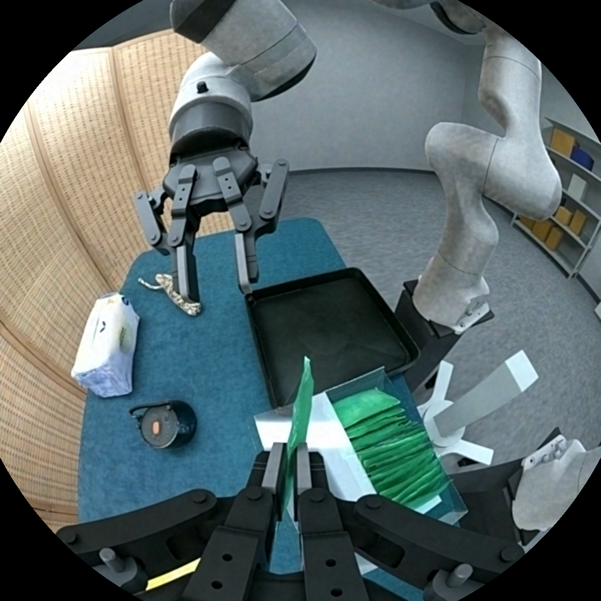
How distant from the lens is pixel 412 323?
0.510 metres

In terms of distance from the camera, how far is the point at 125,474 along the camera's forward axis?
250 mm

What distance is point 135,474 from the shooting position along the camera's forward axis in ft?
0.835

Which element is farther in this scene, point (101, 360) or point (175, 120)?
point (101, 360)

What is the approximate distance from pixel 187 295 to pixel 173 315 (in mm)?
437

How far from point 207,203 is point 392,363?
1.267 ft

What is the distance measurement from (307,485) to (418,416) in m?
0.351

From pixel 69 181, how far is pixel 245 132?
41.05 inches

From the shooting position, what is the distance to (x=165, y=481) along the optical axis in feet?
0.845

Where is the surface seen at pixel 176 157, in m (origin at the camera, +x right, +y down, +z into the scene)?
(-0.109, -0.126, 0.158)

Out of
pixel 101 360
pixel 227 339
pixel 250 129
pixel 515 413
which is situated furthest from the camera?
pixel 515 413

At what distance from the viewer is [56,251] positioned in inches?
21.07

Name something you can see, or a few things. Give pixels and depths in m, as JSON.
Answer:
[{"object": "black cylinder", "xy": [165, 421], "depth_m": 0.292}]

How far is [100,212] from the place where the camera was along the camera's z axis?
2.464 feet

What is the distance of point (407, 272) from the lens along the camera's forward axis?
1652mm

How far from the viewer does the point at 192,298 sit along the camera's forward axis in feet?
0.469

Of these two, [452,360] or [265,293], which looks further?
[452,360]

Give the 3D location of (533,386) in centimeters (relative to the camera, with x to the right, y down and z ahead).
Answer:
(151.1, 55.5, 89.6)
